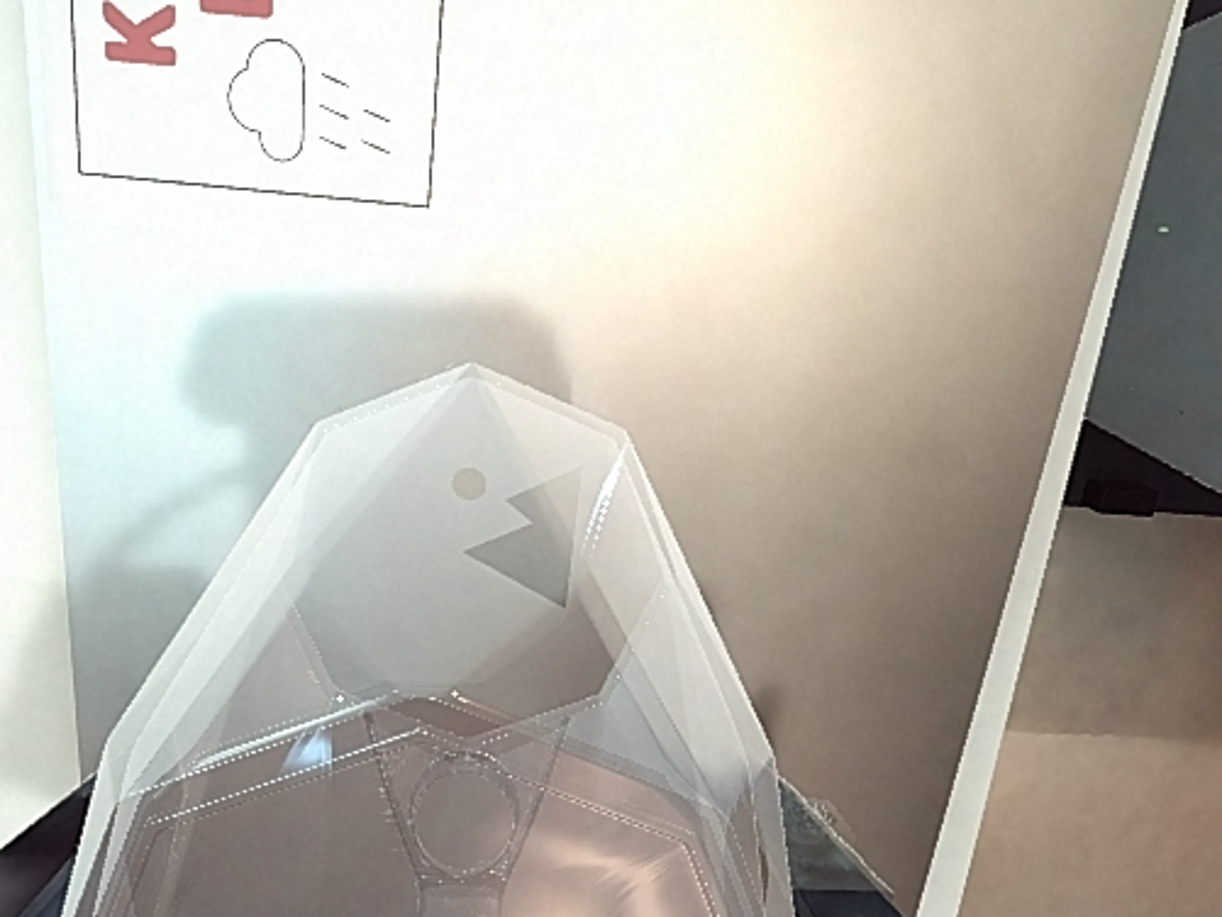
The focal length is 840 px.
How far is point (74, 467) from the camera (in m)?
0.20
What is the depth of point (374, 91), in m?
0.17
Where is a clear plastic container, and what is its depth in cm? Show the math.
Position in the image: (432, 903)
Endpoints: (87, 810), (779, 810)
Size in the image = 779 − 87 = 692 px
Real size ≈ 5.7 cm
Depth = focal length × real size ÷ size in the image = 840 × 5.7 ÷ 692 = 6.9 cm
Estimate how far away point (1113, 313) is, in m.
0.68
